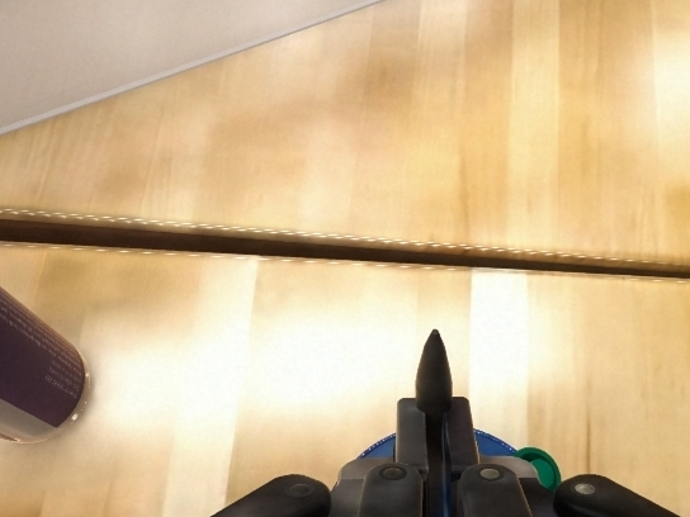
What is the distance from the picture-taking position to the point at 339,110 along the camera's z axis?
0.443m

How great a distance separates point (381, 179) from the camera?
16.80 inches

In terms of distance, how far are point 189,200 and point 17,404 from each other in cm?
13.5

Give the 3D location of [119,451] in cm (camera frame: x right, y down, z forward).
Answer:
(-9.9, 8.5, 38.2)

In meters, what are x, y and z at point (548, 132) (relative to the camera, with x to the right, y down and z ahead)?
(0.107, -0.066, 0.432)

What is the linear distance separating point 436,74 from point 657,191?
0.435 feet

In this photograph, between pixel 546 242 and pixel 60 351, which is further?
pixel 546 242

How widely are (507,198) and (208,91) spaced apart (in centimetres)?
17.0

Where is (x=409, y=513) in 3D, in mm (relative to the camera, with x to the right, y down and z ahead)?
(12, 48, 158)

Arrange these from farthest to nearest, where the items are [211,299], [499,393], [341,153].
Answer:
1. [341,153]
2. [211,299]
3. [499,393]

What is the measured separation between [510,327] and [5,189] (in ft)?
0.864

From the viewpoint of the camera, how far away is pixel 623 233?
40.8cm

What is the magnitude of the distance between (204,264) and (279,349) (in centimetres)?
5.8

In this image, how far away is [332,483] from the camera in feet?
1.217

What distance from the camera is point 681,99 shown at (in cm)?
43.5

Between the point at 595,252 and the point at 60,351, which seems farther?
the point at 595,252

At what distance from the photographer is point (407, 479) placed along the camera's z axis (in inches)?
6.69

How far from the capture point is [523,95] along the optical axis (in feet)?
1.446

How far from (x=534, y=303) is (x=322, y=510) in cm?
25.3

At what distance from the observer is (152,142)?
442 millimetres

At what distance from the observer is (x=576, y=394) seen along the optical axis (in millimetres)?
379

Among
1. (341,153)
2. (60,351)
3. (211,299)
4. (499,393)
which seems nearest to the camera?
(60,351)

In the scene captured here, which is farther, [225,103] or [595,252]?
[225,103]
